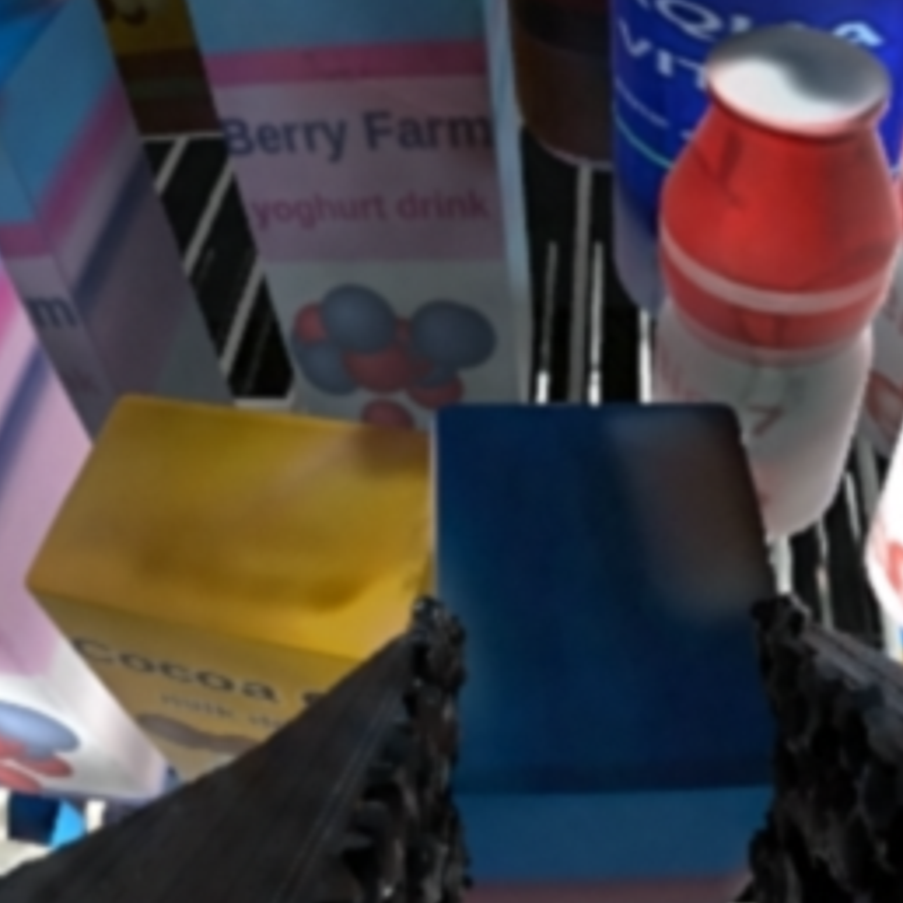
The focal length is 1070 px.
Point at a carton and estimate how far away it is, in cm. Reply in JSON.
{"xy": [309, 50], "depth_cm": 15.9}
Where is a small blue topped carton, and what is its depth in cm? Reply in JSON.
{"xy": [624, 670], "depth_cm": 8.1}
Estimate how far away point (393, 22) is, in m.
0.15
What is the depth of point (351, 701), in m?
0.06
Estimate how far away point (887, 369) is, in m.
0.20
